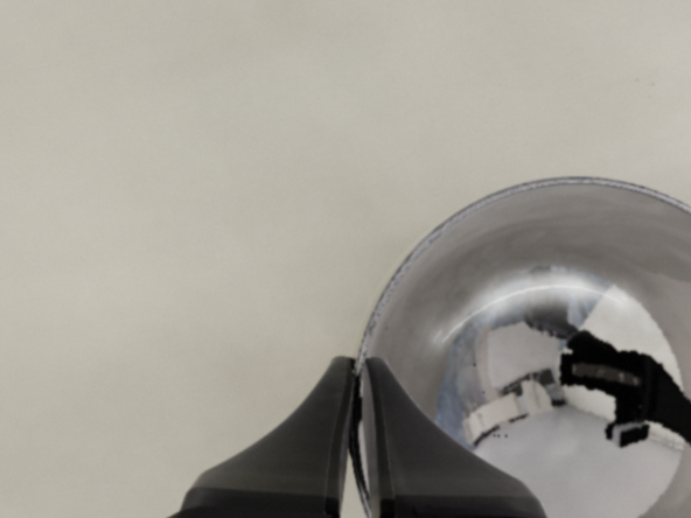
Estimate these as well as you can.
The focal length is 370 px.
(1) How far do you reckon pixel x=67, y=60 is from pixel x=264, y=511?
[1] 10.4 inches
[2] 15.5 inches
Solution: [1]
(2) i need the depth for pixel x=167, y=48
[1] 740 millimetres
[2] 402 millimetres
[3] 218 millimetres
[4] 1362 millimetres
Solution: [3]
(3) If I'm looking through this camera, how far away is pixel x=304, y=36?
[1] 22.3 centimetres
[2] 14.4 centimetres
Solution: [1]
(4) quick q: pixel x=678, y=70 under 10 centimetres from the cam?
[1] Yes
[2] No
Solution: [2]
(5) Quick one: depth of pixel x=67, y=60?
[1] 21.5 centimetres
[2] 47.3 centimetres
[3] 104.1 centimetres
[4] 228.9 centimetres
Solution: [1]
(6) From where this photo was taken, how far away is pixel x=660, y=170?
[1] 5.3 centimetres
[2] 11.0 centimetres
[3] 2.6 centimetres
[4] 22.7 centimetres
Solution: [4]
